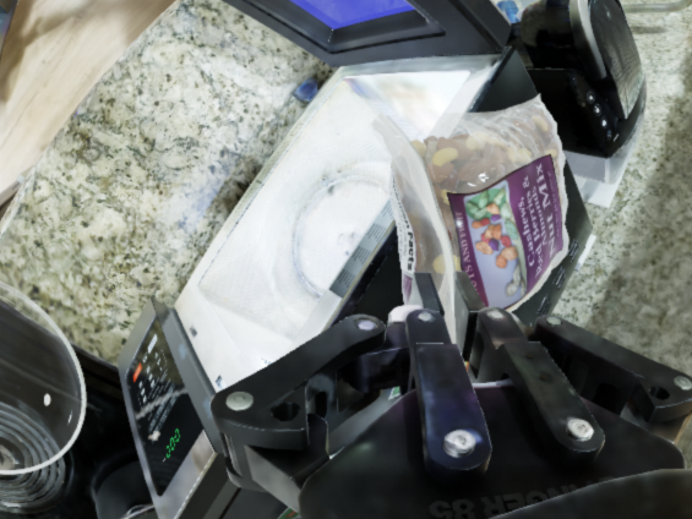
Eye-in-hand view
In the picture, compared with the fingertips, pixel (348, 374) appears lower.
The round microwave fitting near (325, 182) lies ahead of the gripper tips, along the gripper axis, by 0.329 m.
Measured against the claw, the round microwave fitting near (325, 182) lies left.
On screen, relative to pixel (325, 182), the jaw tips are lower.
